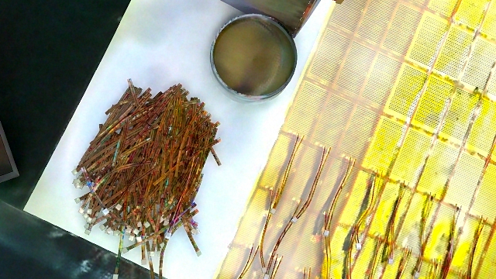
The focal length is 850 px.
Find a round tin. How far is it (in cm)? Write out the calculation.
Pixel: (250, 67)
Opposite edges: (253, 13), (253, 104)
Span in the image = 104 - 13 = 91 px
True span ≈ 7.4 cm
Distance = focal length · true span / span in the image = 850 · 7.4 / 91 = 69.1 cm
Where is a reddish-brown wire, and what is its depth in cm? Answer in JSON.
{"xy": [105, 211], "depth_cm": 65.9}
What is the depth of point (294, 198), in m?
0.69
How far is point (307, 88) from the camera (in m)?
0.71
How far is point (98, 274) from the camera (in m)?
0.67
